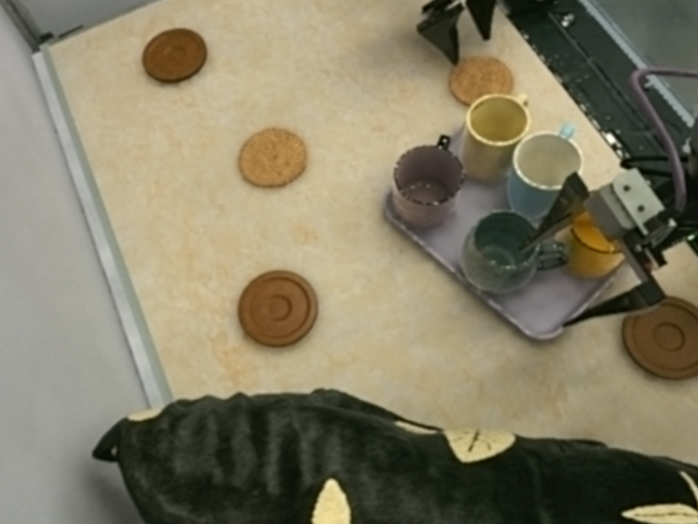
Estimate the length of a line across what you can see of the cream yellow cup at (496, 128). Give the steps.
Real span ≈ 11.9 cm
Opposite edges: (485, 182), (503, 94)
Span in the image = sqrt((503 - 485)^2 + (182 - 94)^2) = 90 px
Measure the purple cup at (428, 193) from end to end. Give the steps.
Real span ≈ 11.4 cm
Opposite edges: (428, 145), (428, 230)
Span in the image = 230 - 145 = 85 px
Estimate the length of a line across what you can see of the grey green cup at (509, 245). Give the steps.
Real span ≈ 9.7 cm
Opposite edges: (493, 210), (526, 281)
Span in the image = sqrt((526 - 493)^2 + (281 - 210)^2) = 78 px
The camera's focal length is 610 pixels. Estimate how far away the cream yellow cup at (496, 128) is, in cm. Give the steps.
Distance = focal length * real span / span in the image = 610 * 11.9 / 90 = 80.7 cm
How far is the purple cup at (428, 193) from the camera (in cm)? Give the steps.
Distance = focal length * real span / span in the image = 610 * 11.4 / 85 = 81.8 cm
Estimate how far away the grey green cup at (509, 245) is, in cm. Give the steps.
Distance = focal length * real span / span in the image = 610 * 9.7 / 78 = 75.9 cm
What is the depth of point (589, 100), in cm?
92.1
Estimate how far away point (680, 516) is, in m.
0.482
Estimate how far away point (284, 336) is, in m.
0.820
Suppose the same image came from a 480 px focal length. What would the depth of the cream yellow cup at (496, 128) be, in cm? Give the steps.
Distance = focal length * real span / span in the image = 480 * 11.9 / 90 = 63.5 cm
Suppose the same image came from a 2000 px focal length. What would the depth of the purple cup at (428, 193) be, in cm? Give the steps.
Distance = focal length * real span / span in the image = 2000 * 11.4 / 85 = 268.2 cm
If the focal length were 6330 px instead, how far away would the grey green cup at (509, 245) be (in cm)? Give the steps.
Distance = focal length * real span / span in the image = 6330 * 9.7 / 78 = 787.2 cm
